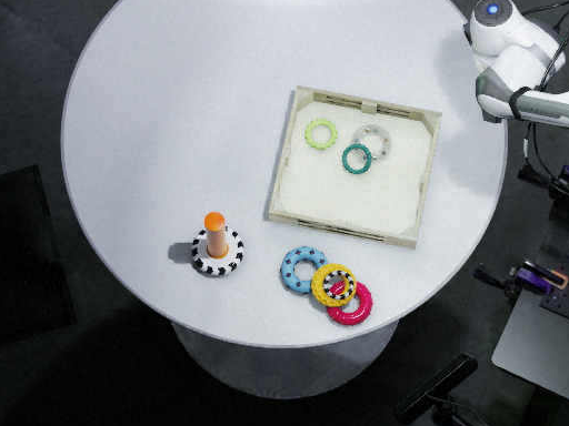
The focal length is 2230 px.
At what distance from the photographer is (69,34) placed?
5750mm

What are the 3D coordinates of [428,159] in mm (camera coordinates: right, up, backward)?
(290, 109, -4497)

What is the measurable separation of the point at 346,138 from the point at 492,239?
114.1 centimetres

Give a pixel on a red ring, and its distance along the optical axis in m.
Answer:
(365,301), 4.376 m

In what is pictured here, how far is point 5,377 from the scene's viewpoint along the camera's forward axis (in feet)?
17.911

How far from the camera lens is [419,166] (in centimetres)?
449.1

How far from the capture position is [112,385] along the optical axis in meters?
5.450

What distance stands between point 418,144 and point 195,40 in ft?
1.678

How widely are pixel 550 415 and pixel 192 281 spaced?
4.134ft

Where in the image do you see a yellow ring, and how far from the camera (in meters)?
(329, 267), 4.374 meters

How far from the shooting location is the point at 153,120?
4533mm

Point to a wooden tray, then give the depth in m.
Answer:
[377,200], 4.469 m

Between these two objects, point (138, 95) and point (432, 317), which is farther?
point (432, 317)

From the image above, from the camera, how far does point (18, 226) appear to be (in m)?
5.583

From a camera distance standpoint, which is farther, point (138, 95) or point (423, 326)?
point (423, 326)

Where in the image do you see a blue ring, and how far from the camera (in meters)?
(301,286), 4.385 meters

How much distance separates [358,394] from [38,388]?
0.783 metres

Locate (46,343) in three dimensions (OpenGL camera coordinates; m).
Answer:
(-0.588, -0.322, -5.486)

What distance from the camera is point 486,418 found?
17.766ft

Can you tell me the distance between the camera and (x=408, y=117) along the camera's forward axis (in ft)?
14.816

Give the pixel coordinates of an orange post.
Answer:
(217, 242)
